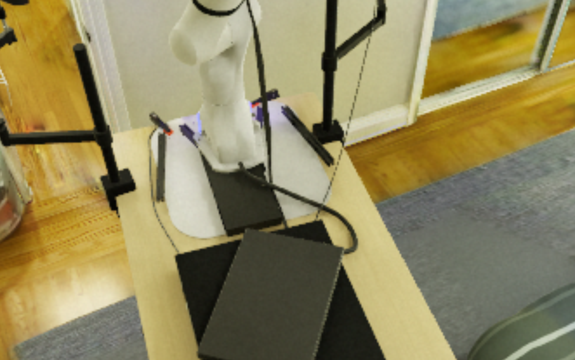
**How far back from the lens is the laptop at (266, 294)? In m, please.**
1.47 metres.

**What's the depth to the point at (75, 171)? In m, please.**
3.18 metres.

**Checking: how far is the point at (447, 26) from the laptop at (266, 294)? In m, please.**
2.07 metres.

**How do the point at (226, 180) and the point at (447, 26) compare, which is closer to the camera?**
The point at (226, 180).

